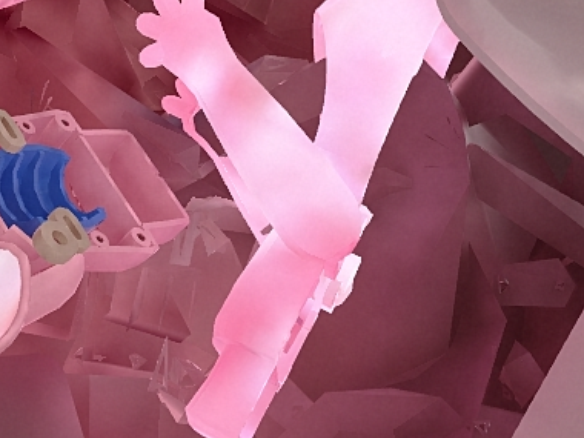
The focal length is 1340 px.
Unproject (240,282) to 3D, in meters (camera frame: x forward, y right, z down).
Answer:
(0.223, -0.009, 0.010)

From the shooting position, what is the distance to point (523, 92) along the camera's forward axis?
0.181 m

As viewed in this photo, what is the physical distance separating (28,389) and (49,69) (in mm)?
110

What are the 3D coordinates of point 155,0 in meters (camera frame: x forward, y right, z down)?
(0.224, -0.023, -0.037)

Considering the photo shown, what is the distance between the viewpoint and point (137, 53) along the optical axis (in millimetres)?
297

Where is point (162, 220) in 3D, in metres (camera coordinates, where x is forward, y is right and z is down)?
(0.248, -0.024, 0.000)

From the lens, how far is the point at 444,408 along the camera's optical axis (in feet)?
0.822

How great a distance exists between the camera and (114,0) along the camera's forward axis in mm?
293

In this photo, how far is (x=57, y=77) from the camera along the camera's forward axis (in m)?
0.257

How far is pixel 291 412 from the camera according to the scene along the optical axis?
0.250 m

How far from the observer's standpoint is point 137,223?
0.768ft

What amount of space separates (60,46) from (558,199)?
104 millimetres

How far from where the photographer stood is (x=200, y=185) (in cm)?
28.7

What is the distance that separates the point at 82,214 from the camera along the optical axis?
23.1 centimetres

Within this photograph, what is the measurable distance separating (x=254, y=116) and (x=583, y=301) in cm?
8.2
